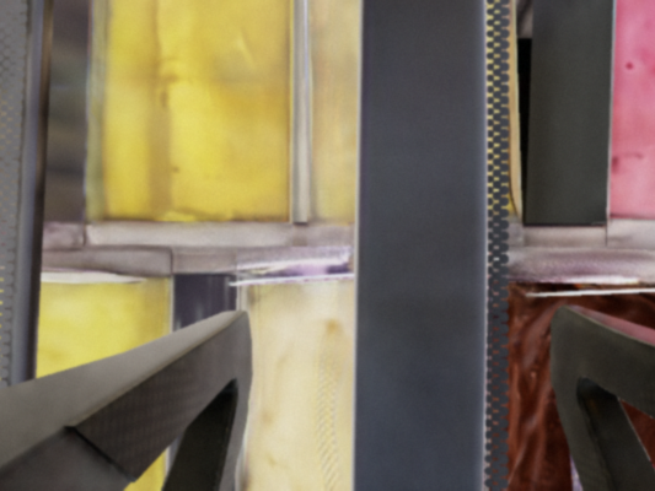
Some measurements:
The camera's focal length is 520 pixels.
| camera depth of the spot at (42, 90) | 17.2 centimeters |
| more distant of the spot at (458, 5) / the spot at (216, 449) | the spot at (458, 5) |
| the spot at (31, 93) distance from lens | 17.1 centimeters |
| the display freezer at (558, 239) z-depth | 28.1 centimeters |
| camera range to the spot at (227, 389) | 9.1 centimeters |
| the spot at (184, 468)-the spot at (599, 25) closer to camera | the spot at (184, 468) |
